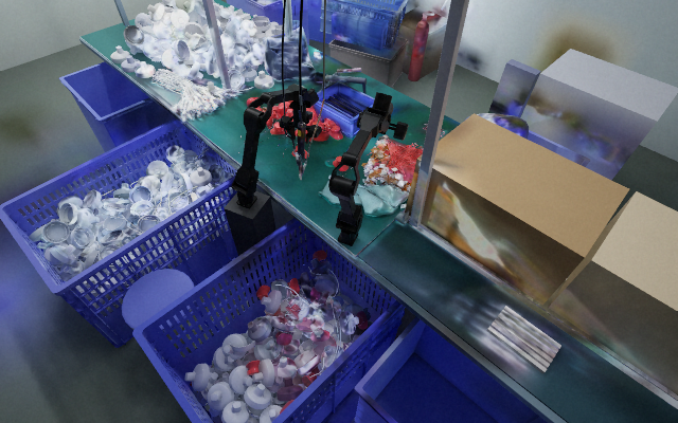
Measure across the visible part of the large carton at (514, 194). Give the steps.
Actual span ≈ 48.7 cm
Endpoints: (472, 258), (545, 148)
Span in pixels = √((545 - 472)² + (258 - 148)²) = 132 px
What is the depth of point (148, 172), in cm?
225.3
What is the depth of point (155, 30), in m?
2.36
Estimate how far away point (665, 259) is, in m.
1.16
